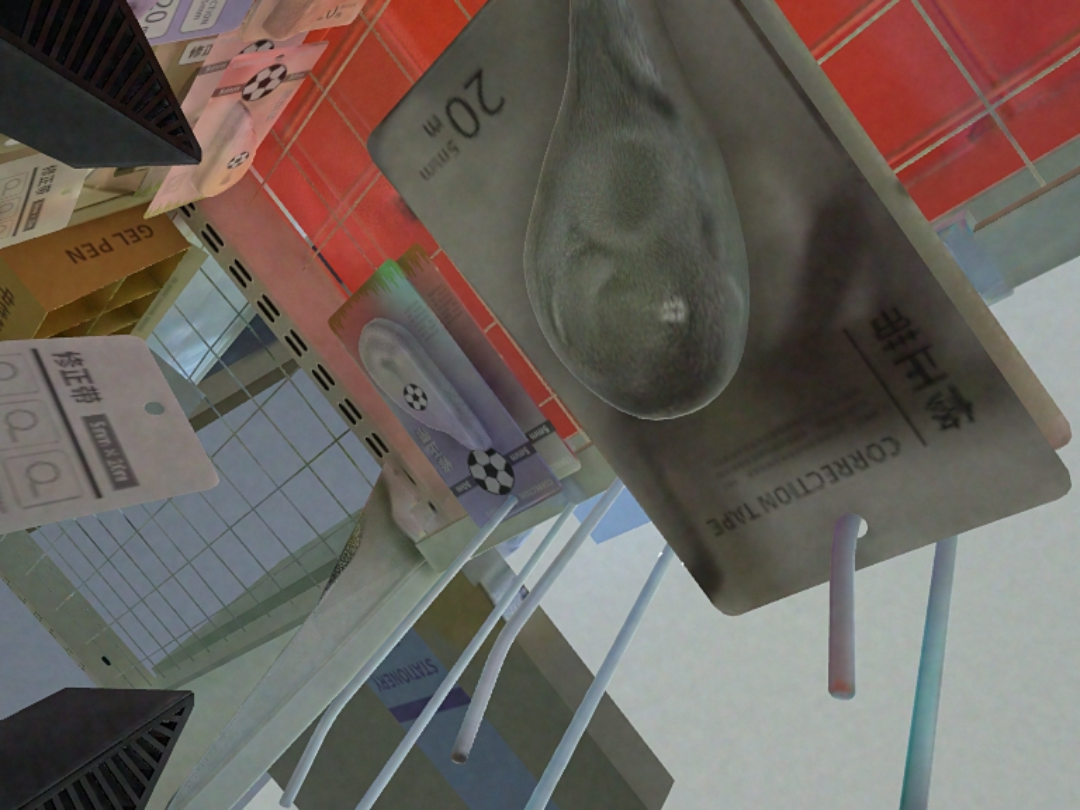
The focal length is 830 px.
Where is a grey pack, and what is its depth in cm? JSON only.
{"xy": [675, 242], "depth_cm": 17.8}
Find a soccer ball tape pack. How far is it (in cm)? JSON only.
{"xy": [418, 383], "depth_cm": 47.0}
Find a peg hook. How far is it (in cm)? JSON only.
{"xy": [921, 760], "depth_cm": 17.4}
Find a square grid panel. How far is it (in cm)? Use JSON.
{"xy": [971, 82], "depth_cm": 38.0}
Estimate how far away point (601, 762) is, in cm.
72.7
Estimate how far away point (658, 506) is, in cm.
22.3
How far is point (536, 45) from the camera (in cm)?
18.7
